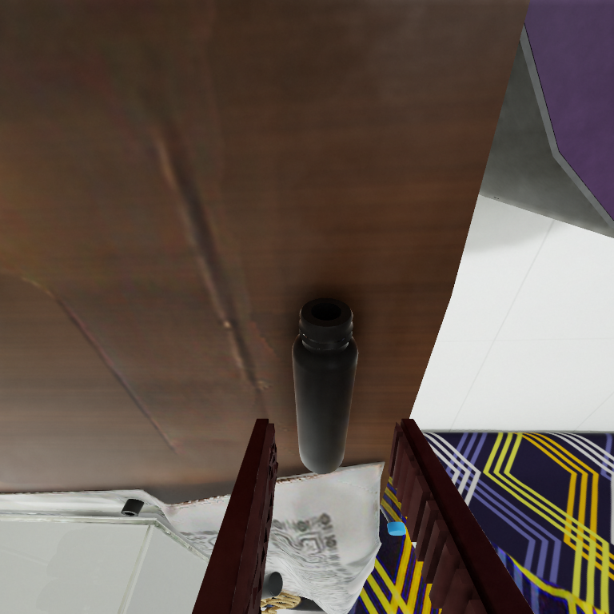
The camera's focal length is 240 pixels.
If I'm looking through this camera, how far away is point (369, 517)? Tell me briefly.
Roughly 164 mm from the viewpoint.

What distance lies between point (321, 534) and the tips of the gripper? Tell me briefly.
136 mm, roughly.

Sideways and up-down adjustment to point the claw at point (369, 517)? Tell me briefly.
Roughly 33 mm right and 117 mm down.

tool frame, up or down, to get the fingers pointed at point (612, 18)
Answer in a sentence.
It's up.

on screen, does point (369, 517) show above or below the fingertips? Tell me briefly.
Point (369, 517) appears below the fingertips in the photo.

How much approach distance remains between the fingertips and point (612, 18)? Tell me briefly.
Looks like 85 mm.

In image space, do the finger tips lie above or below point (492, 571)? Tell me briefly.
The finger tips appear above point (492, 571) in the photo.

